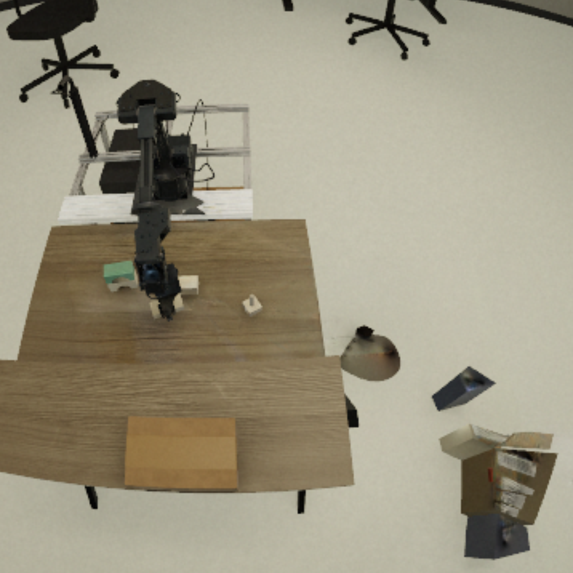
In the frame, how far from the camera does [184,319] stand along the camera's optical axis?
835mm

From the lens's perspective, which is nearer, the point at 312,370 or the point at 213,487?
the point at 213,487

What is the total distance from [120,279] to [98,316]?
9.1 cm

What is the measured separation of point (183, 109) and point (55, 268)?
2.117 ft

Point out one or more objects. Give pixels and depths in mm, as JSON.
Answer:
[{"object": "cardboard box", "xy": [199, 453], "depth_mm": 523}]

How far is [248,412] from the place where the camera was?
2.040ft

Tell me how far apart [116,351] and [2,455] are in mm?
311

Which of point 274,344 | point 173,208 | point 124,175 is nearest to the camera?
point 274,344

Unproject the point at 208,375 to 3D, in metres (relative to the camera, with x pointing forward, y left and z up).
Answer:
(0.647, 0.119, -0.140)

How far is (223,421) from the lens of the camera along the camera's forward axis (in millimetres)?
549

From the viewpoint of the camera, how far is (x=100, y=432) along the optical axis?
1.906 feet

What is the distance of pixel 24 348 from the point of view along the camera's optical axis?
76.5cm

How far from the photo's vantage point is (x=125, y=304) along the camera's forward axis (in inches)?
33.05

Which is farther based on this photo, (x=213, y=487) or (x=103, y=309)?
(x=103, y=309)

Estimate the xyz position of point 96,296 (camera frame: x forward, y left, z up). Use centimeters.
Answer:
(84.3, 40.2, -2.8)

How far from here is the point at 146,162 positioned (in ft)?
2.110

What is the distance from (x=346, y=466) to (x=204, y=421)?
0.219 metres

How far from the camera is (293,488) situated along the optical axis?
1.860 ft
